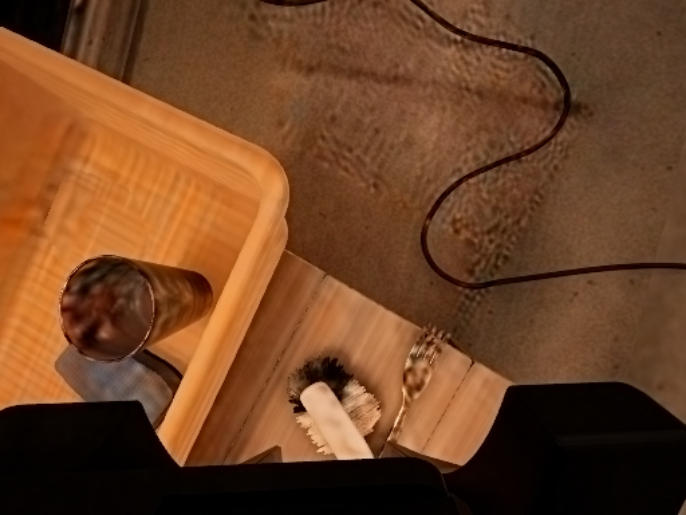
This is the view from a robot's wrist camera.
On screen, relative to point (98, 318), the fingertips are lower.
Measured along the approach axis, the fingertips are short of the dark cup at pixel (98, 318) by 13 cm.
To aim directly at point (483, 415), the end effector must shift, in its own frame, down.
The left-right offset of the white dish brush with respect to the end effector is 1 cm right.
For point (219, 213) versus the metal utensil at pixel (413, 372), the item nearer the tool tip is the metal utensil.
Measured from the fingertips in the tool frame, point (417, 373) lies 8 cm right, 7 cm down and 13 cm forward.
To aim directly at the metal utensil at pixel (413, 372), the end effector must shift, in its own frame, down.
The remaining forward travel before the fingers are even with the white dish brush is 11 cm.
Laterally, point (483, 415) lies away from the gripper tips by 13 cm right.
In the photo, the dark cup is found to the left of the gripper.
